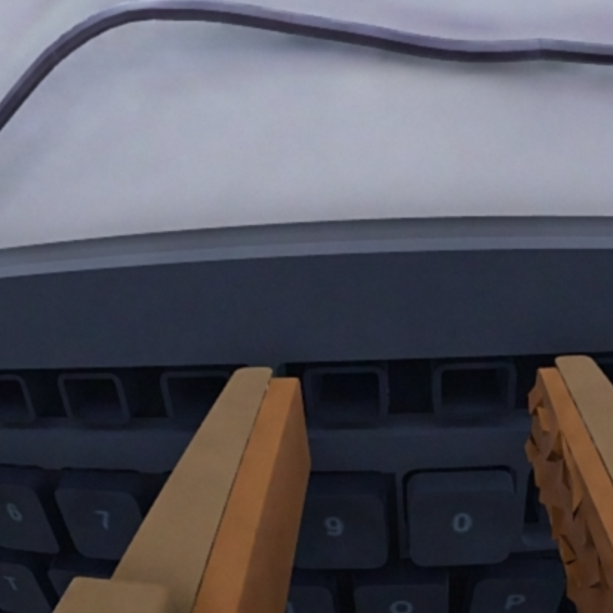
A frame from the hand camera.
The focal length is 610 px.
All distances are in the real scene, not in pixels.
<question>Calculate the distance from the spot at pixel (x=422, y=453) to the spot at pixel (x=311, y=593). Round it.</question>
<answer>From the spot at pixel (x=422, y=453) to the spot at pixel (x=311, y=593) it is 3 centimeters.</answer>
<question>Please report the distance between the lens and the dark keycap seen at (x=440, y=533). Round it.</question>
<answer>The dark keycap seen at (x=440, y=533) appears at a camera distance of 9 centimeters.</answer>
<question>Work out how far the spot at pixel (x=311, y=593) is from the camera's viewpoint. Round it.</question>
<answer>The z-distance from the camera to the spot at pixel (x=311, y=593) is 9 centimeters.</answer>
<question>Depth estimate for the spot at pixel (x=188, y=259), please. Round it.</question>
<answer>The camera is separated from the spot at pixel (x=188, y=259) by 8 centimeters.</answer>
<question>How far into the scene is the spot at pixel (x=422, y=453), counting from the camera? Round it.</question>
<answer>In this image, the depth of the spot at pixel (x=422, y=453) is roughly 8 centimeters.</answer>
